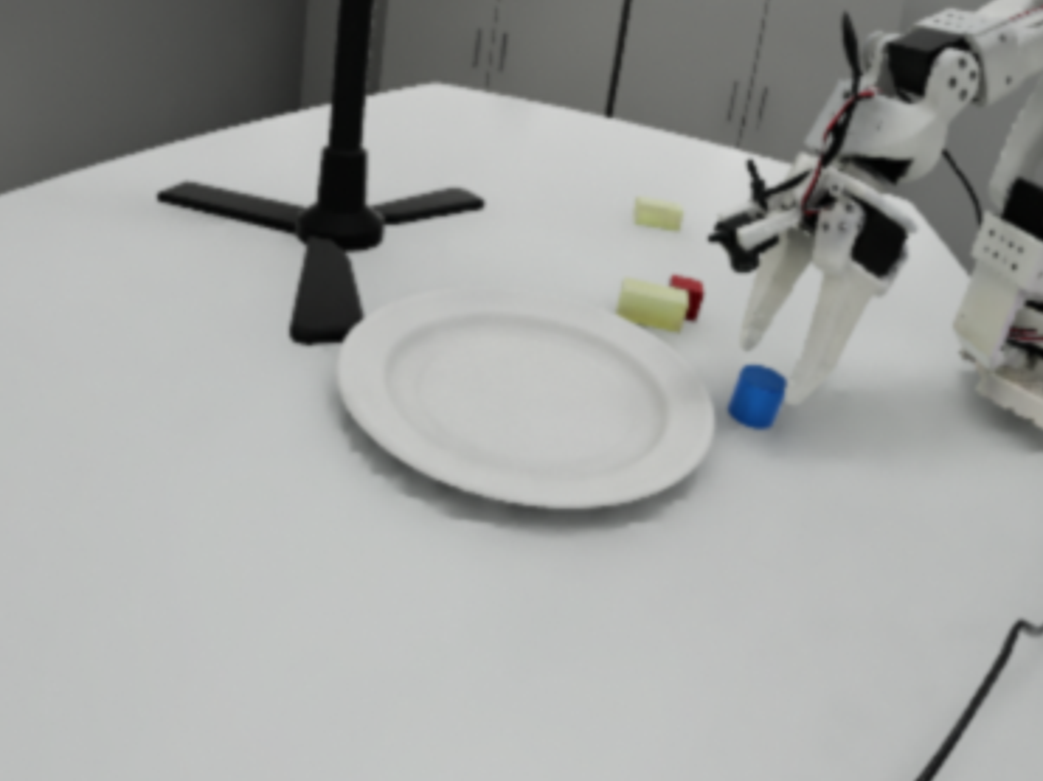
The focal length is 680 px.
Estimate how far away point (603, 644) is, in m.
0.187
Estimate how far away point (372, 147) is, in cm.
68.2
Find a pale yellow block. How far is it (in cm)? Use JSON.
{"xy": [636, 293], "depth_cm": 38.1}
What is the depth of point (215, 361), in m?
0.304
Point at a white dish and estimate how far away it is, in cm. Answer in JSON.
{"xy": [476, 358], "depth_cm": 33.2}
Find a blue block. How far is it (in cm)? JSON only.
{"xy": [749, 394], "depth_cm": 29.8}
